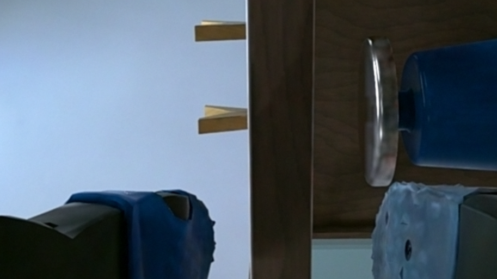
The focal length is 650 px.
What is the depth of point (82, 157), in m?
1.55
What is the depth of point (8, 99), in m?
1.75
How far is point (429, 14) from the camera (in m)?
0.26
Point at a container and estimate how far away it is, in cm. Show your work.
Position in the image: (452, 88)
Edge pixels: (445, 46), (445, 167)
Apparent size = 167 - 46 = 121 px
Real size ≈ 3.7 cm
Depth = focal length · real size / apparent size = 650 · 3.7 / 121 = 19.9 cm
